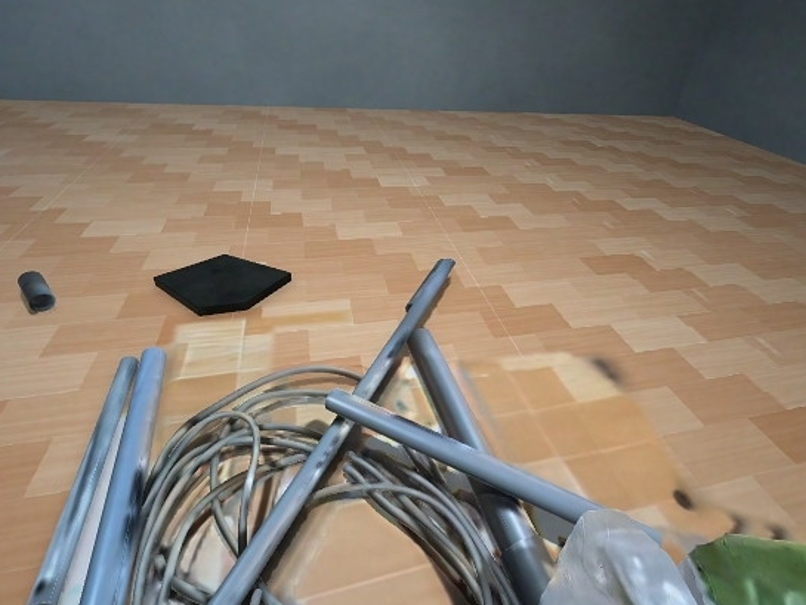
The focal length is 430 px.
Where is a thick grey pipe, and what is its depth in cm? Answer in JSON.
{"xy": [516, 527], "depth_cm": 43.8}
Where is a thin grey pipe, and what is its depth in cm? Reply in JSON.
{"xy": [43, 604], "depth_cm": 37.2}
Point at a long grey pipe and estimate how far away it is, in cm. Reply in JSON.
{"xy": [397, 432], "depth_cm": 49.3}
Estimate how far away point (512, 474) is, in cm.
46.1
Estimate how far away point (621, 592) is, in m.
0.363
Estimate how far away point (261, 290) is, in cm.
76.5
